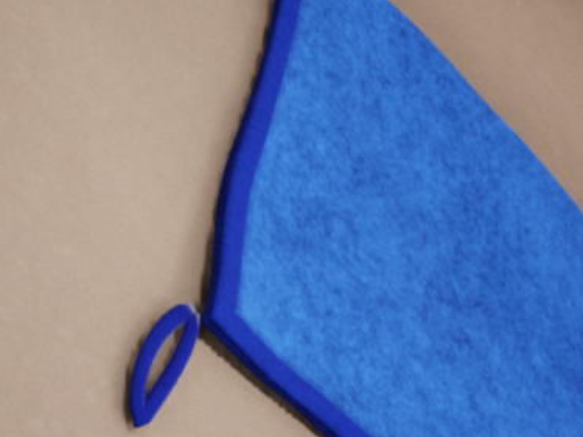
[request] Distance, point column 101, row 131 to point column 381, row 151? Use inches. No need to be exact.
[reply] 4 in
[request] What is the distance between the camera and point column 415, row 41? Use inches. No need to be exact.
[reply] 32 in
[request] How far apart, point to point, are point column 95, row 339 and point column 145, row 304? Use inches. No need to be exact.
[reply] 1 in
[request] Find the depth of point column 95, row 339. Use inches. No need to be exact.
[reply] 26 in
